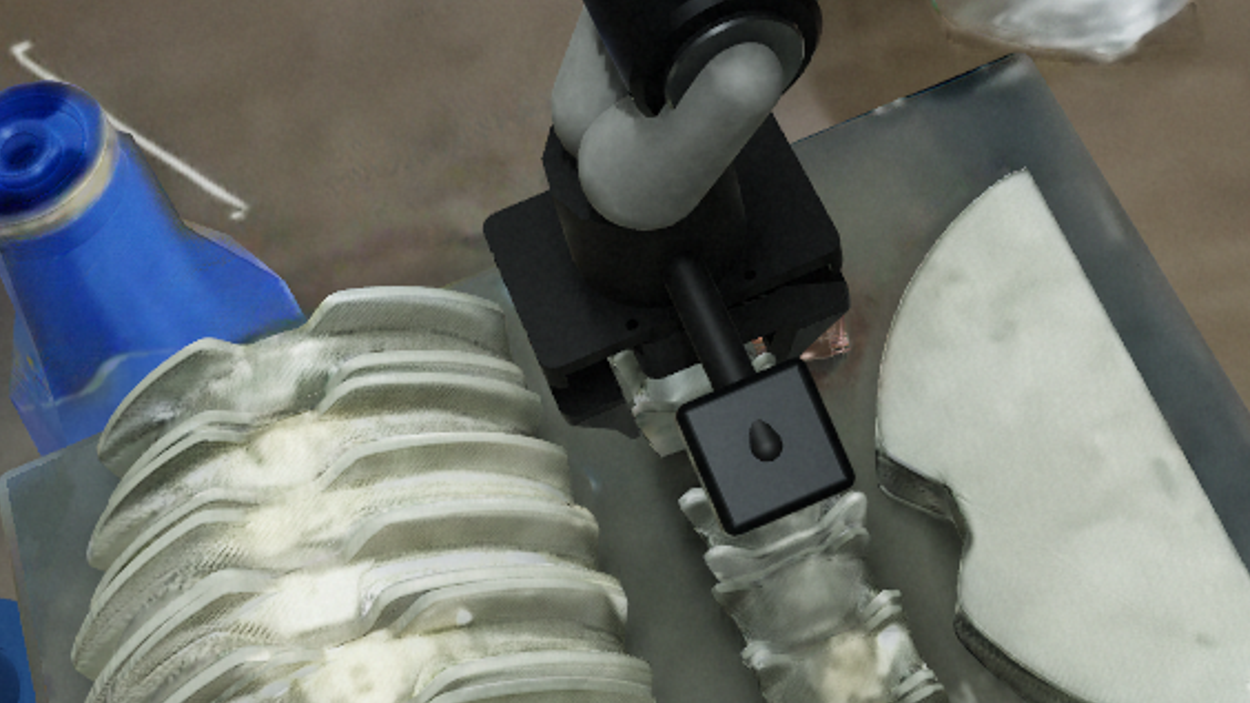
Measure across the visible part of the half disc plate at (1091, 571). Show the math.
True size: about 9.0 cm
Edges: (957, 588), (1187, 462)
Size in the image = sqrt((1187 - 957)^2 + (588 - 462)^2) = 262 px
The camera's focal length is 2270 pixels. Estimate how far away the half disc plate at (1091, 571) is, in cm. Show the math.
Depth = focal length * true size / size in the image = 2270 * 9.0 / 262 = 78.0 cm
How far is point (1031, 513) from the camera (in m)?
0.774
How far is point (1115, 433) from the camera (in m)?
0.785
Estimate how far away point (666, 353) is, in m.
0.717
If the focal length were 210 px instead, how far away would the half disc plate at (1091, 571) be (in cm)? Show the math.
Depth = focal length * true size / size in the image = 210 * 9.0 / 262 = 7.2 cm
